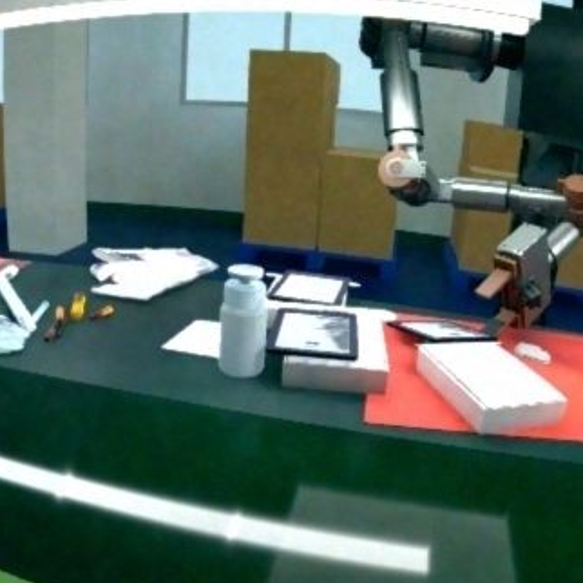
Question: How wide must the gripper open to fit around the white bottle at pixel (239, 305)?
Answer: About 0.05m

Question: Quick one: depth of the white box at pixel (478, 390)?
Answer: About 0.64m

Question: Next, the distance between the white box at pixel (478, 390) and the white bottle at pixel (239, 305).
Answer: About 0.30m

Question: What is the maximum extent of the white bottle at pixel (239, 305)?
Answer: About 0.14m

